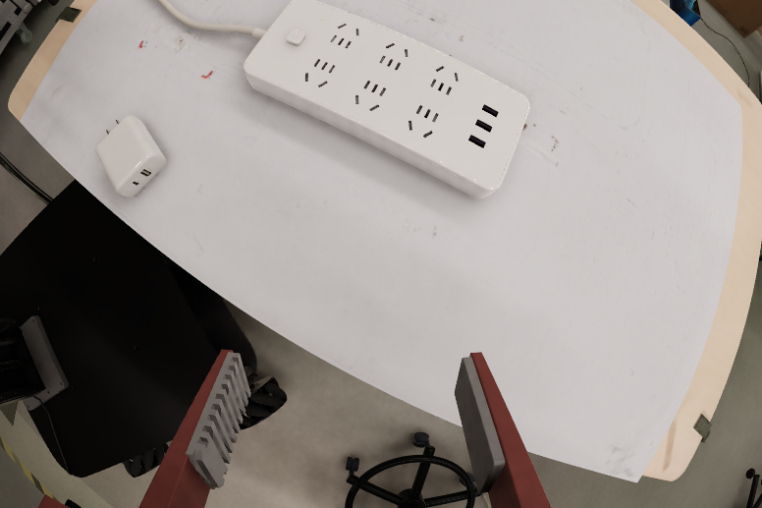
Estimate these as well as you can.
Operator: In its own camera frame, must the tool tip rise or drop to point straight at the white power strip cord?
A. up B. down
Robot: A.
Operator: To center the gripper on the white power strip cord, go left or right?
A. right B. left
Robot: B.
Operator: distance from fingertips to the white usb wall charger?
A. 25.4 cm B. 269.9 cm C. 122.7 cm D. 55.8 cm
Robot: A.
Operator: Which side would I find the white power strip seen at [450, 103] on relative to my fingers, left or right?
A. left B. right
Robot: B.
Operator: Pixel [354, 360], pixel [170, 124]: which is nearer to the fingertips?
A. pixel [354, 360] B. pixel [170, 124]
Robot: A.
